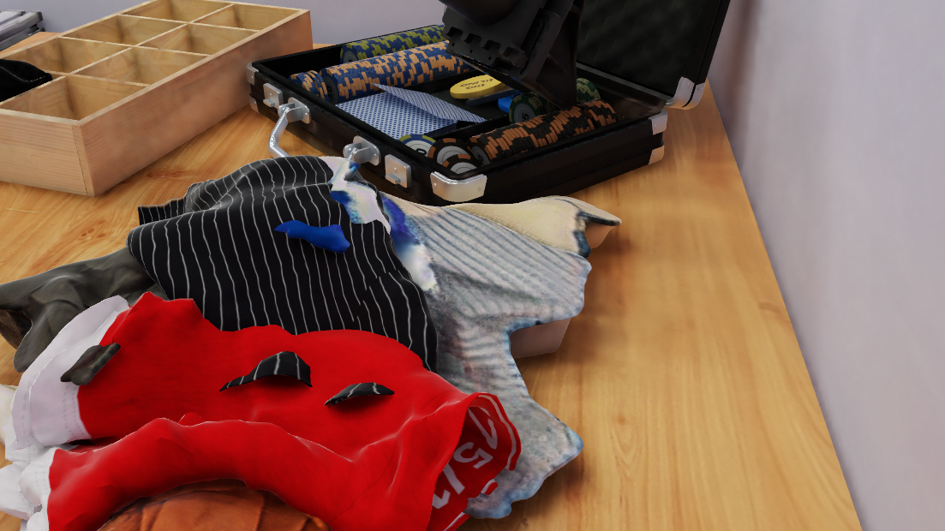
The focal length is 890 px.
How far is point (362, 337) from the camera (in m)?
0.403
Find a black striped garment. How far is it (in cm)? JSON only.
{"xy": [212, 236], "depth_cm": 42.6}
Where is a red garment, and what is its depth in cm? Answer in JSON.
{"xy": [158, 443], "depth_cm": 31.8}
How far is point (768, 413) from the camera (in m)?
0.425
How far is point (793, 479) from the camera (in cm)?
38.7
